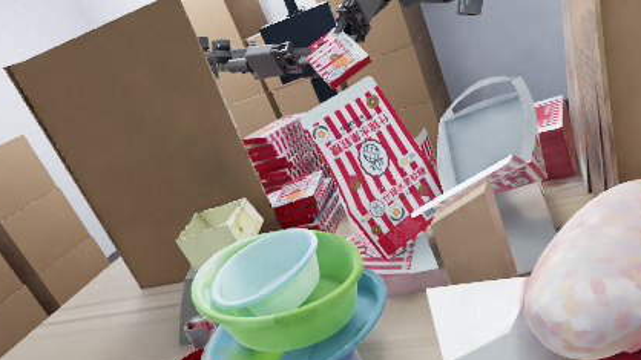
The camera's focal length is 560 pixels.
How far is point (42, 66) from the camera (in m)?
1.494
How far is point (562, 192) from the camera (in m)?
1.396
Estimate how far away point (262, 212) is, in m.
1.527
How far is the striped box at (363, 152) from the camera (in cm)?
123.0
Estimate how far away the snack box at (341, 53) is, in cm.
155.2
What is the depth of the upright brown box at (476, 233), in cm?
98.2
